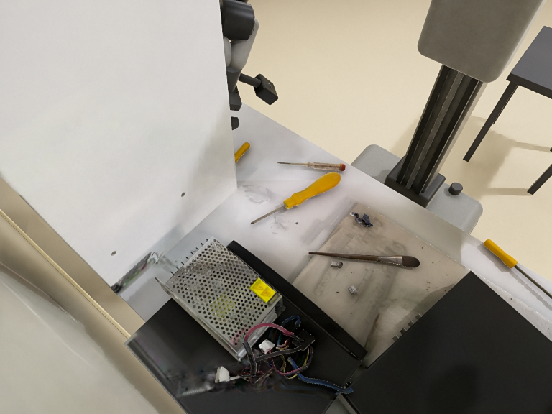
What is the Euclidean distance between the large yellow screwdriver located at 318,185 and the coloured wires located at 258,365 (meters)? Round it.
=> roughly 0.32 m
Depth order question: does the silver power supply located at 233,309 come after the clear voltage tester located at 340,167 going away from the camera?
=> nope
How far is the clear voltage tester located at 340,167 away from the silver power supply located at 233,309 (meters)? Round it.
=> roughly 0.34 m
